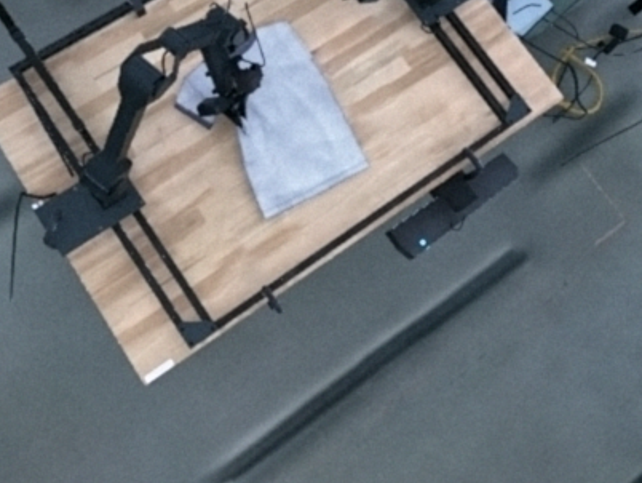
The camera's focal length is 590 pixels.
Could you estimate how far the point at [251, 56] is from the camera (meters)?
1.40 metres

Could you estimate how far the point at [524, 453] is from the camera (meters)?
2.14 metres

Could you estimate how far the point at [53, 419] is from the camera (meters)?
1.91 metres

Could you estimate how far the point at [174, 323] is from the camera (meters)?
1.27 metres

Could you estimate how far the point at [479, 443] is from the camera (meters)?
2.12 metres

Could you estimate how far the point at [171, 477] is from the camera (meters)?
1.95 metres

